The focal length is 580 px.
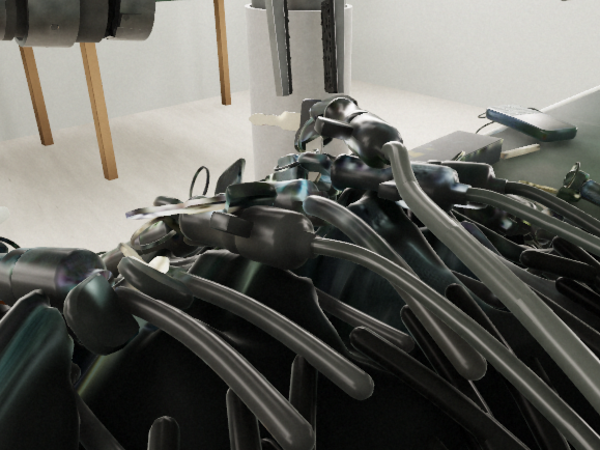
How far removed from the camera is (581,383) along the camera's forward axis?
0.118 metres

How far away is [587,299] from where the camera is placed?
0.714 ft

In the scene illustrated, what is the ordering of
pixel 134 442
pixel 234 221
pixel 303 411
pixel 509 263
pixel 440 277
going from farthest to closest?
pixel 509 263 → pixel 440 277 → pixel 234 221 → pixel 134 442 → pixel 303 411

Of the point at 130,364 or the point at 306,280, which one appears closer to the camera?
the point at 130,364

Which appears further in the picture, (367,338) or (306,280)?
(306,280)

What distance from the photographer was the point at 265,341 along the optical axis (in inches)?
7.31

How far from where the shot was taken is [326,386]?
169 millimetres

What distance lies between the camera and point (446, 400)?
159mm

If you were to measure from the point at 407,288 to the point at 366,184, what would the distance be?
0.295 feet

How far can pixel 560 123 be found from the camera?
2.110 ft

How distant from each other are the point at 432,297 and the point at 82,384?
11.7 centimetres

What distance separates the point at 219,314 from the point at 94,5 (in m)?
0.303

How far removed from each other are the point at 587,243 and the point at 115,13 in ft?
1.224

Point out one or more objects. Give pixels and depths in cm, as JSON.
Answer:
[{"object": "dark grey cylinder", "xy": [359, 123], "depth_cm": 24.7}, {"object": "dark grey cable", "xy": [365, 385], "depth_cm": 14.5}, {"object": "mobile phone", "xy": [551, 127], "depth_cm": 63.3}, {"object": "black ignition switch", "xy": [254, 227], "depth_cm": 20.4}]

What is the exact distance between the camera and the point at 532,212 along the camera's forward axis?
8.49 inches

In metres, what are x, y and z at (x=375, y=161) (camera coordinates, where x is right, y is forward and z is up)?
(0.032, 0.240, 0.027)

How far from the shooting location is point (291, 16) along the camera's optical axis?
79.6 cm

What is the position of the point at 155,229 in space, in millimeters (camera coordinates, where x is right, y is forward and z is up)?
(-69, 280, -2)
